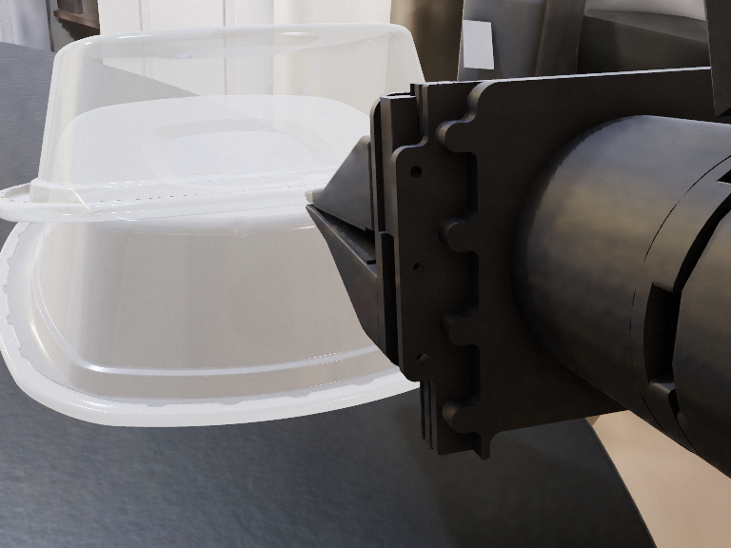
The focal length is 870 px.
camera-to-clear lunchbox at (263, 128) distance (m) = 0.268
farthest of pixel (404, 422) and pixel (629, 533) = pixel (404, 422)
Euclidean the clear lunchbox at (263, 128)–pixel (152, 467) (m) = 0.106
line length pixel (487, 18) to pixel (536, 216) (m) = 1.434
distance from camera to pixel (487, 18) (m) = 1.523
